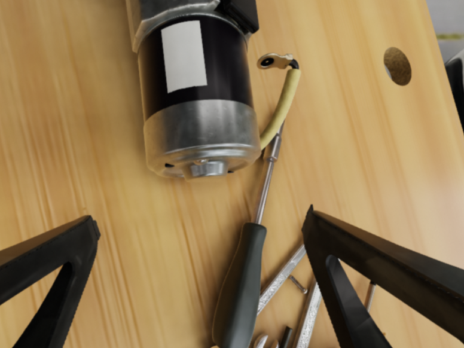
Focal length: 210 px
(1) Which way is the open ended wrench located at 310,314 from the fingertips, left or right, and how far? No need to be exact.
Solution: right 4 inches
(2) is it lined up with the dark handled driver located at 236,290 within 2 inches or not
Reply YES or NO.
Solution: NO
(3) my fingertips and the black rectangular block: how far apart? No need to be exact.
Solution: about 4 inches
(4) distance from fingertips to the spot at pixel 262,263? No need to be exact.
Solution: about 4 inches
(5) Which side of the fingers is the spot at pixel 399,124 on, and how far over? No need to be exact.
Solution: right 9 inches
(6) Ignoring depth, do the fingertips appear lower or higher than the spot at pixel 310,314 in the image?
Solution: higher
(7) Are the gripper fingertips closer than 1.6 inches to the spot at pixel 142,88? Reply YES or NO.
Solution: NO
